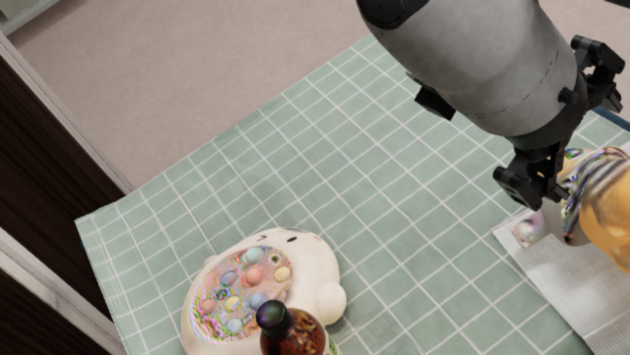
Camera-to-point at x=494, y=137 range in inches? Leave out the unit.
35.8

At what distance from the camera does the point at x=589, y=314 appear in inches? Leave out the unit.
27.7

Depth of the point at x=507, y=198 from the viewer in inches? Leave out the unit.
33.0

